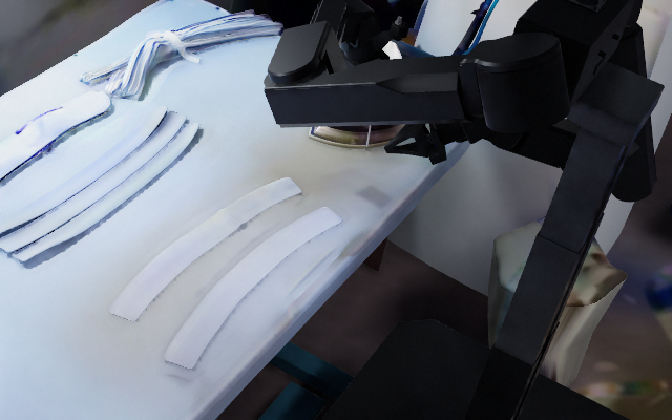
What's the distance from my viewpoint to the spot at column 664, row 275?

Approximately 3.26m.

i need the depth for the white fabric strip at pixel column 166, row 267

I'd estimate 1.80m.

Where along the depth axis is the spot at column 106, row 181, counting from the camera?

Depth: 1.94m.

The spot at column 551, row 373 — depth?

About 2.70m.

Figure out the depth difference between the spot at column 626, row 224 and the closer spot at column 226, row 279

About 1.63m.

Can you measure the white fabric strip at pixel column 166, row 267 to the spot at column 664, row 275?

I get 1.91m.

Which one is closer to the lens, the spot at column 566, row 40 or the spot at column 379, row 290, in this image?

That would be the spot at column 566, row 40.

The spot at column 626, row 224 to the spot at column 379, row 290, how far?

roughly 0.90m

